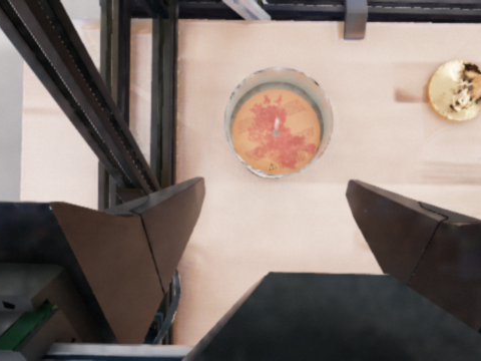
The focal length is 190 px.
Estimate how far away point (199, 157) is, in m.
0.225
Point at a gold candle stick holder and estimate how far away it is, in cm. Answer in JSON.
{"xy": [457, 89], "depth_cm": 20.7}
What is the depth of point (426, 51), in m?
0.223
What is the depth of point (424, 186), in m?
0.222
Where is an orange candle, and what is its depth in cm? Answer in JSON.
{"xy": [256, 84], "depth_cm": 15.1}
